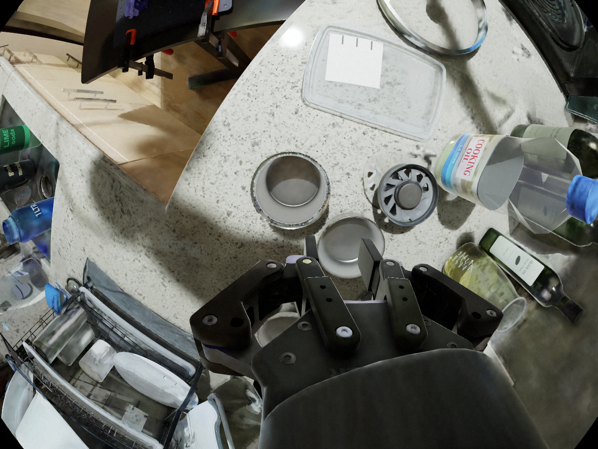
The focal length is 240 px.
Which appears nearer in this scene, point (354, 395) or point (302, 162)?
point (354, 395)

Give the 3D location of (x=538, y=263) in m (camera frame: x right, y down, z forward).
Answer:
(0.389, 0.063, 0.257)

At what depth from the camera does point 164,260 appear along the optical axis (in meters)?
0.449

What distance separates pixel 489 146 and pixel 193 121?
4.270ft

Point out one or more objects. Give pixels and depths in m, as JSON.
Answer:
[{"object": "black dish rack", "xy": [105, 420], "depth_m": 0.315}, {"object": "clear plastic container lid", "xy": [353, 88], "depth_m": 0.330}, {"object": "steel cup", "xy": [289, 185], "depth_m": 0.390}, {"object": "cooking oil bottle", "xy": [515, 185], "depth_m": 0.184}, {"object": "slim bottle", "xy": [544, 292], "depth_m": 0.227}]

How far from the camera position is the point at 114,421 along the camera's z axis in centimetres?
26.4

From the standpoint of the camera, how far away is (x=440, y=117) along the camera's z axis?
0.339 metres

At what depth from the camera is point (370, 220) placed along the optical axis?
0.363m

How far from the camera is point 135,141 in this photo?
586 mm

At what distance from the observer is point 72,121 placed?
414 millimetres

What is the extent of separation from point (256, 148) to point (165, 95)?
115.8 centimetres

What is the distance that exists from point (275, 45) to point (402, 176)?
28.1 centimetres

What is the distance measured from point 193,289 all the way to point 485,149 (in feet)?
1.870

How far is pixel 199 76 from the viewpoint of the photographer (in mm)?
976

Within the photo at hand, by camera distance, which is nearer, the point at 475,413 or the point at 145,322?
the point at 475,413

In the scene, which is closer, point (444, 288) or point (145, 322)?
point (444, 288)

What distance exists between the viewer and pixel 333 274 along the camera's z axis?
398 mm

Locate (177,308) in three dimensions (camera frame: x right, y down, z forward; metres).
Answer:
(-0.280, 0.193, 0.494)
